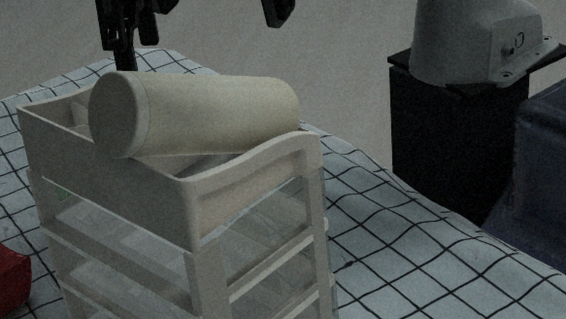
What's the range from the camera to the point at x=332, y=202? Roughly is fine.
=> About 102 cm.
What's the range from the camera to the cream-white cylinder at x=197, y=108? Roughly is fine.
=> About 66 cm.
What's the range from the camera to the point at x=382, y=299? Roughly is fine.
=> About 88 cm.
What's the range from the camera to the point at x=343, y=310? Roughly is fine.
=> About 87 cm.
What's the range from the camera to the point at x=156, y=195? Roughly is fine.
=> About 66 cm.
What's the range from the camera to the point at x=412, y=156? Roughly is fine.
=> About 135 cm.
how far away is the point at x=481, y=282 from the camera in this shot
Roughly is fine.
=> About 89 cm.
